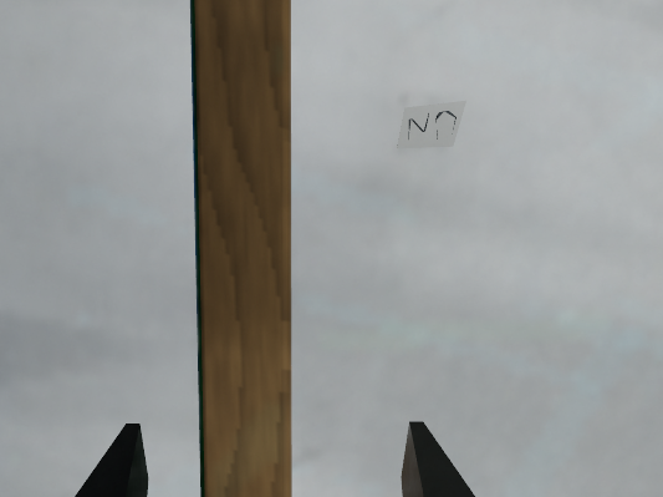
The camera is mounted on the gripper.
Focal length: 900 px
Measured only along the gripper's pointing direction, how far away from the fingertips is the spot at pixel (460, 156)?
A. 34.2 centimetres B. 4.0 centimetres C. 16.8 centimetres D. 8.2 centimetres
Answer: C.
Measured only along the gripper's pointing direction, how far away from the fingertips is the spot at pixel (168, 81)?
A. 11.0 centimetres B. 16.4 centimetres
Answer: B.
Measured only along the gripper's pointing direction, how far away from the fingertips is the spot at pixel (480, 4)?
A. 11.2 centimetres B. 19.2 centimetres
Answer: B.
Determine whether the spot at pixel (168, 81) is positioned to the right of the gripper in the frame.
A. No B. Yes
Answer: A.
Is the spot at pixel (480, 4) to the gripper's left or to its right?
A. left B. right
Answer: B.
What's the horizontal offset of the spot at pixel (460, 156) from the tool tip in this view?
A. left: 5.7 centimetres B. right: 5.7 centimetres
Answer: B.
